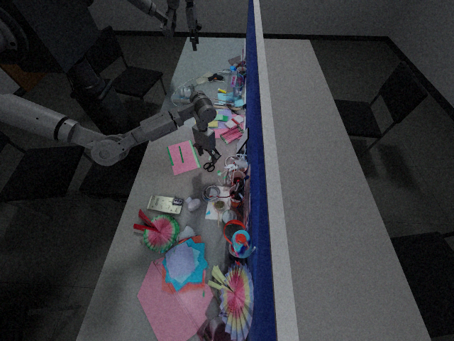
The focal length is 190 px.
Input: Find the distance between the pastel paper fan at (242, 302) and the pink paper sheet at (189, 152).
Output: The distance is about 29.9 inches.
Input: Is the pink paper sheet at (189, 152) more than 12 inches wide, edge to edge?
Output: No
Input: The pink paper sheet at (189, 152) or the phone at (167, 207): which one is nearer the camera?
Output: It's the phone.
